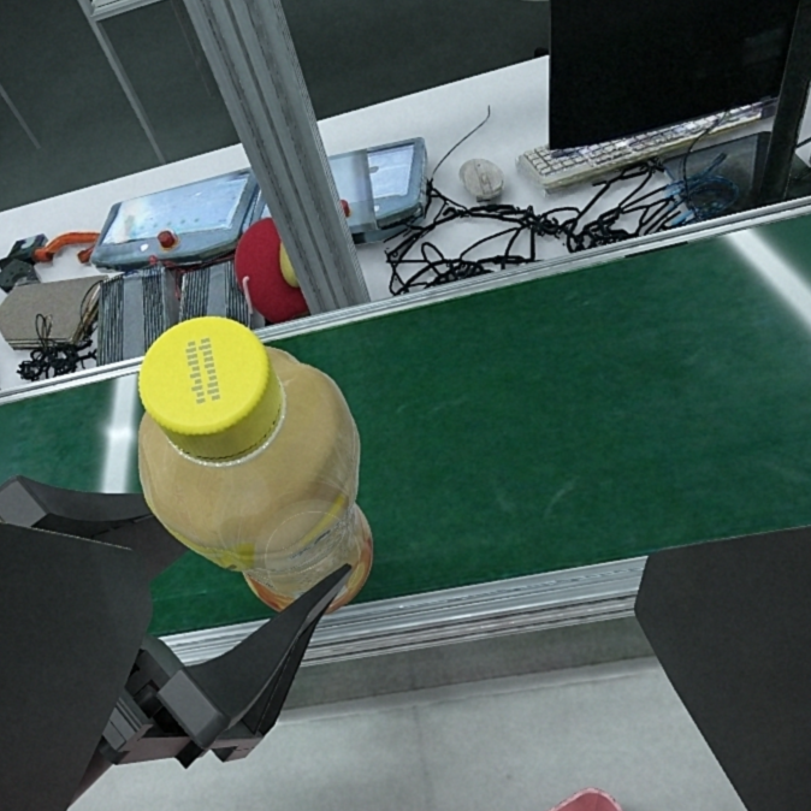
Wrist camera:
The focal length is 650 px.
[request] Say whether point x=755, y=526 is less than 18 centimetres from the pincer tips. (Y/N)
[reply] N
[request] Which side would I find point x=693, y=342 on relative to my fingers, left or right?
[reply] right
[request] Tell me how to nudge the arm so it's aiming right at point x=114, y=724. Don't use digits.
[reply] left by seven centimetres / down by nine centimetres
